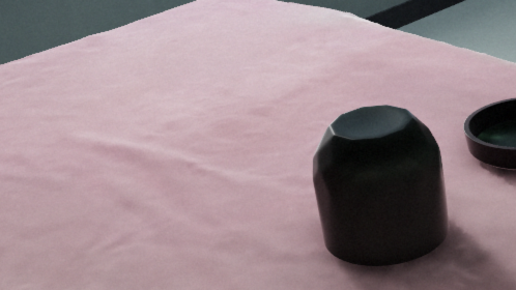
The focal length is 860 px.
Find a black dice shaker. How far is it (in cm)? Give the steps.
Position in the image: (375, 171)
Edge pixels: (369, 106), (389, 264)
Apparent size = sqrt((389 - 369)**2 + (264 - 106)**2) = 159 px
Physical size ~ 9.0 cm
Depth = focal length * physical size / apparent size = 860 * 9.0 / 159 = 48.7 cm
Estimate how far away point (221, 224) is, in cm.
54.6
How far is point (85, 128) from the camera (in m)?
0.73
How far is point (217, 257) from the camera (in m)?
0.51
